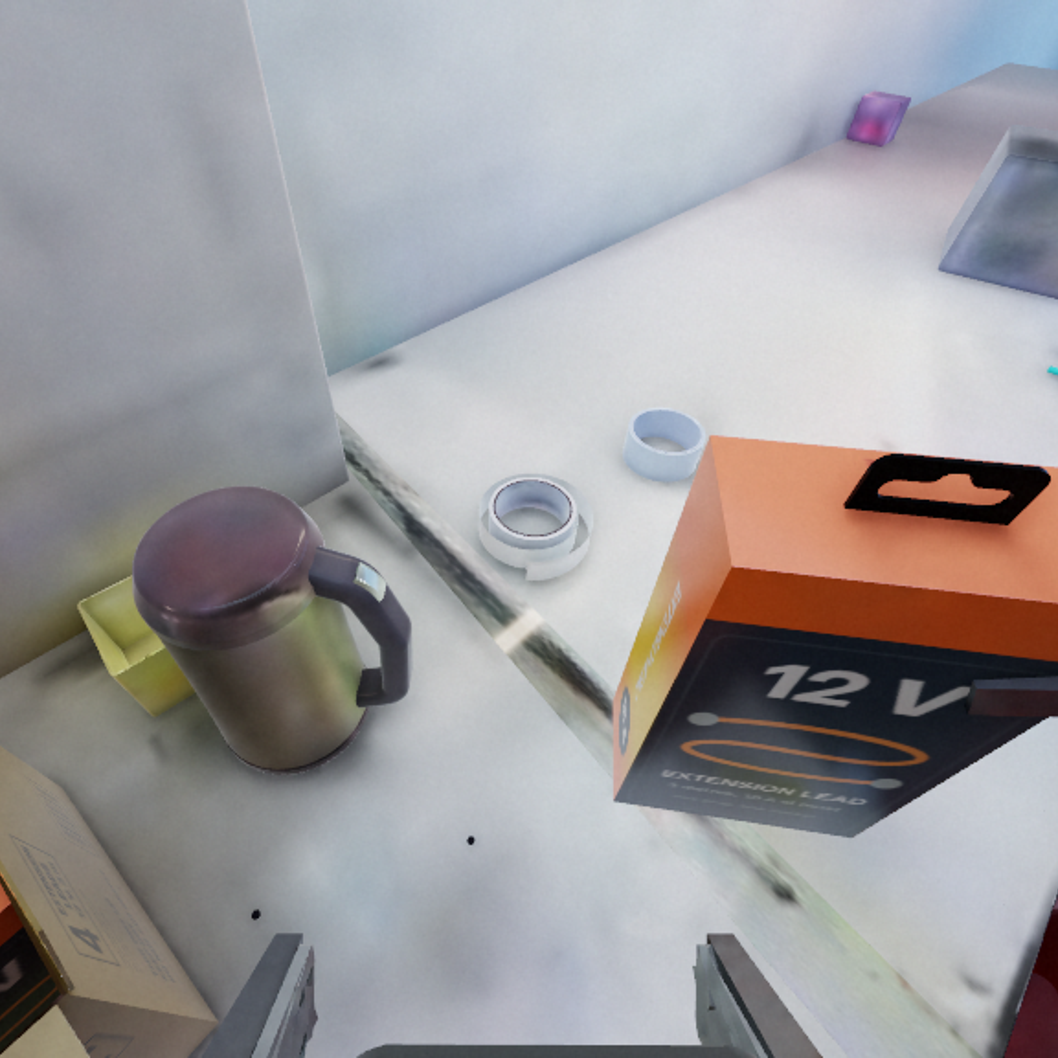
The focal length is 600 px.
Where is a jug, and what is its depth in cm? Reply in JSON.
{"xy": [322, 697], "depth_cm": 44.7}
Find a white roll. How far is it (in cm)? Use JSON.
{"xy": [564, 506], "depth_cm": 66.8}
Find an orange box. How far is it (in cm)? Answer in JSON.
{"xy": [810, 682], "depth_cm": 18.5}
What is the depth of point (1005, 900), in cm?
44.1
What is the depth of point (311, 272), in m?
0.779
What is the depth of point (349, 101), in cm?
69.4
